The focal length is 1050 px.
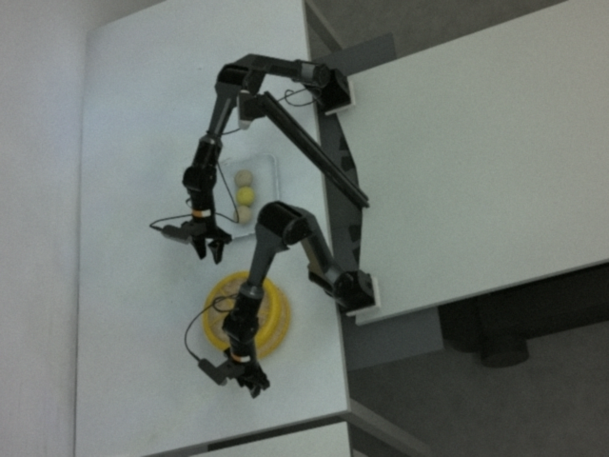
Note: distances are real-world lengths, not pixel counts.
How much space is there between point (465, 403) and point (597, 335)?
1.422ft

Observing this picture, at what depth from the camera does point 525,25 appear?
2.696 m

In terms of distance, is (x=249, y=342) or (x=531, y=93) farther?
(x=531, y=93)

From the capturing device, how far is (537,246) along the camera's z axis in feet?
8.060

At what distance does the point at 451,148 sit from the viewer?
8.707 feet

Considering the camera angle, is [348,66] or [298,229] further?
[348,66]

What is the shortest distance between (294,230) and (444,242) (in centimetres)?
50.6

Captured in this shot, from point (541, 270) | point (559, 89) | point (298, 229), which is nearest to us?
point (298, 229)

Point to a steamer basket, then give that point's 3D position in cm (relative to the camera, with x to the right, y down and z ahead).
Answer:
(278,335), at (-6.5, 26.5, 259.7)

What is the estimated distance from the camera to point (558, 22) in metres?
2.658

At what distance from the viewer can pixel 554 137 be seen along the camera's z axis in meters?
2.542

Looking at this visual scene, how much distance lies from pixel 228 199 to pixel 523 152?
0.800 metres

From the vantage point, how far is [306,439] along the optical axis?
98.34 inches

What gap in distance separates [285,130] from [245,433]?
76.5 centimetres

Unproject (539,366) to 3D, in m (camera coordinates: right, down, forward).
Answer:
(0.689, 0.404, 3.086)

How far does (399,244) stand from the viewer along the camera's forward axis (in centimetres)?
261.5

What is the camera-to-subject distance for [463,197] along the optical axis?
8.485ft

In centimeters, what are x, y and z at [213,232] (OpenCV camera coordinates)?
(-21.9, 1.0, 253.3)
